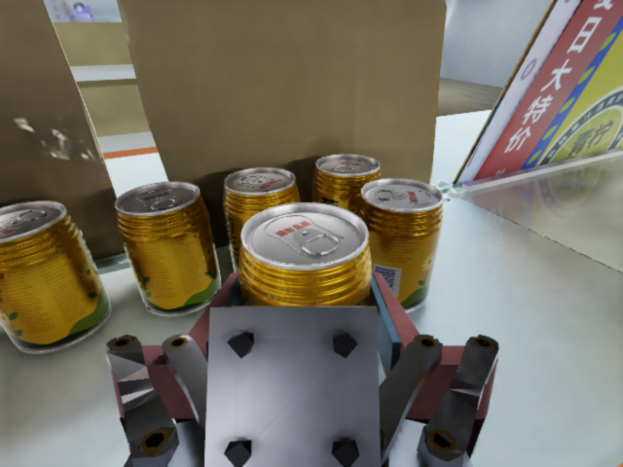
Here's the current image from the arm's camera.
Query: Guess how far the gold can @ (67,307) is from the lens. Measure in centimetres. Just the number.
Result: 22.7
Query: Give me the direct distance from the gold can @ (67,307) to the point at (54,51). Measure in centimetres. Just the number.
Result: 17.6
Query: From where this photo was taken, how far away is the point at (7,373)? Measure in centimetres. Just the number.
Result: 22.1
Query: How far away from the viewer does the point at (148,447) sit? Measure in centimetres. Just the number.
Result: 7.6
Query: How far into the scene is the point at (54,51), counting from the camera? Measure in centimetres. Just the number.
Result: 22.9
